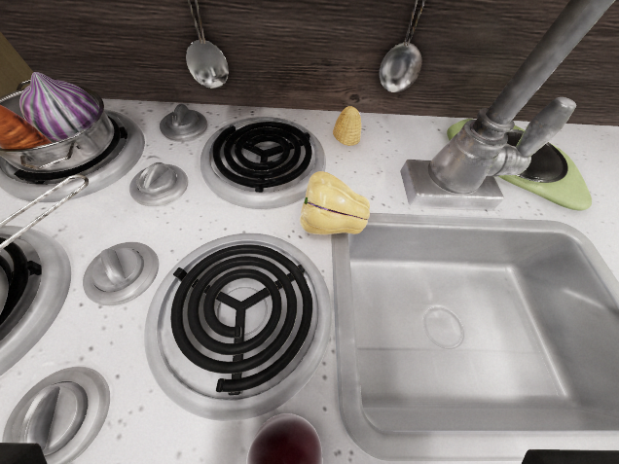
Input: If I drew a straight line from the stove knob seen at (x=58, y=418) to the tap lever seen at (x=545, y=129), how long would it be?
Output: The vector from the stove knob seen at (x=58, y=418) to the tap lever seen at (x=545, y=129) has a length of 15.3 inches.
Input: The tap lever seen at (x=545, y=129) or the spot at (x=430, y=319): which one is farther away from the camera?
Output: Between the tap lever seen at (x=545, y=129) and the spot at (x=430, y=319), the more distant from the lens is the spot at (x=430, y=319).
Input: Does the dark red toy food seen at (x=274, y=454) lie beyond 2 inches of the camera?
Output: yes
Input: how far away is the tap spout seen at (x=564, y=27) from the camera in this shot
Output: The tap spout seen at (x=564, y=27) is at a depth of 6.1 inches.
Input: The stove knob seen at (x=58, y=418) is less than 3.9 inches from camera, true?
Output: no
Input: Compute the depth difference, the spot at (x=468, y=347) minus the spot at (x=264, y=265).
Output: The difference in camera distance, the spot at (x=468, y=347) minus the spot at (x=264, y=265), is 2.3 inches.
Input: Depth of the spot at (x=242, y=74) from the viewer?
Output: The range from the camera to the spot at (x=242, y=74) is 11.7 inches.
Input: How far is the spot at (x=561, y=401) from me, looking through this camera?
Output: The depth at the spot at (x=561, y=401) is 8.9 inches.
